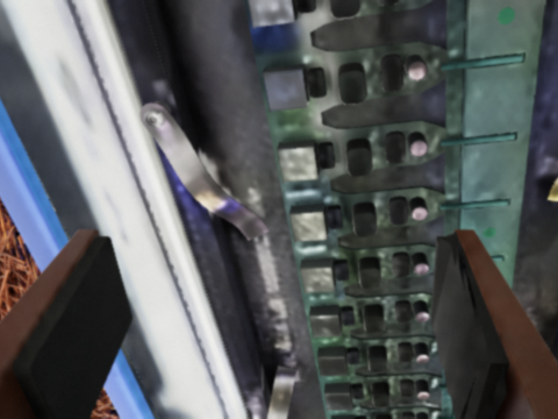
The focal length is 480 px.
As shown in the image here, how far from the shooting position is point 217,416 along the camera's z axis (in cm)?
27.8

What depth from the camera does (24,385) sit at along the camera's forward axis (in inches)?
3.17

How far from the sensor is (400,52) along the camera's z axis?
0.529 ft

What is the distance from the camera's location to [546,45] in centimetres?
15.7

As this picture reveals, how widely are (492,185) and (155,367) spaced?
19.0cm

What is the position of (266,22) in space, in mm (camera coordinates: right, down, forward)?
(-4, -59, 153)

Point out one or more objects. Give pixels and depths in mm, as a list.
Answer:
- green fixture board (305,149): 176 mm

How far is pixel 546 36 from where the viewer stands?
6.11 inches

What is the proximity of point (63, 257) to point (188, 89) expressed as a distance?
0.095 m

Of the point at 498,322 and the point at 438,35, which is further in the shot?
the point at 438,35

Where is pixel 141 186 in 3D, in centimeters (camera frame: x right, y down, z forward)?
(-5.6, -0.9, 20.2)

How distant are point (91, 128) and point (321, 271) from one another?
0.351ft

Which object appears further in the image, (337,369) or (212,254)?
(337,369)

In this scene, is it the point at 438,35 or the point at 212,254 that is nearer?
the point at 438,35

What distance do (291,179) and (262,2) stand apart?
6.3 cm

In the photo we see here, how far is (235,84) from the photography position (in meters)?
0.175

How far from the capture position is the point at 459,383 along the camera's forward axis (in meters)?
0.090

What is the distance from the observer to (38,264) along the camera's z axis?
181 millimetres
